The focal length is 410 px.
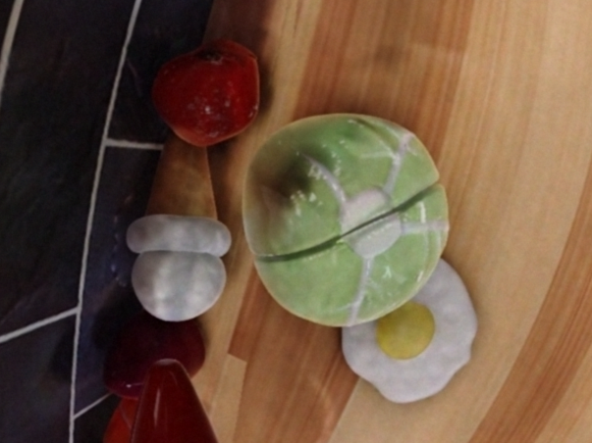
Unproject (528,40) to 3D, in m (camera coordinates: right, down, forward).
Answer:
(0.092, -0.071, 0.132)

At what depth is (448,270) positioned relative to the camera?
142mm

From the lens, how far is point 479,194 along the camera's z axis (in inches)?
5.63

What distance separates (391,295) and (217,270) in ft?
0.224

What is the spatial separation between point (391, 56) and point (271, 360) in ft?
0.443

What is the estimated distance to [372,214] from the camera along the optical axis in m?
0.094

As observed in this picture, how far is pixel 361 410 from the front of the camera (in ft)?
0.530

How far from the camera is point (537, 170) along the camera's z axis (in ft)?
0.447

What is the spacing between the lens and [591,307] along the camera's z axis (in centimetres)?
13.3

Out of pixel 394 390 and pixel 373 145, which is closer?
pixel 373 145

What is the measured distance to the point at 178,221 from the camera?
0.442 feet

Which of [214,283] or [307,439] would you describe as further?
[307,439]

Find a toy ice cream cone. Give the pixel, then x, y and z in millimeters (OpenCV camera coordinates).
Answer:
(175, 209), at (-43, -5, 141)

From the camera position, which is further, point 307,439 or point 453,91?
point 307,439

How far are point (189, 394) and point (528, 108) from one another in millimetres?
148

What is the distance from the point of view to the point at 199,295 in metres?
0.138

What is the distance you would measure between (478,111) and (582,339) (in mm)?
99

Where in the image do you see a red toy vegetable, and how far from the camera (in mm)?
(203, 99), 127 mm

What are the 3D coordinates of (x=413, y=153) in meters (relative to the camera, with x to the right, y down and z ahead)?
(0.031, -0.018, 0.103)
